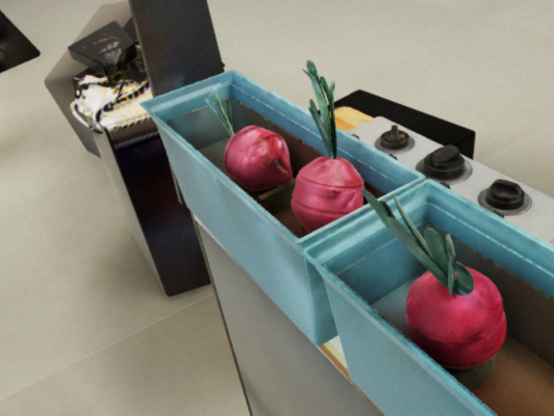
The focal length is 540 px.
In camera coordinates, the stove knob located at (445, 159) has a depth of 59.9 cm.
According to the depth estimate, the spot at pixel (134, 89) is 115.3 cm from the camera.
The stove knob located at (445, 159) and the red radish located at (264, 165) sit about 26.2 cm from each other.
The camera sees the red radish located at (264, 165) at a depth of 42.3 cm.
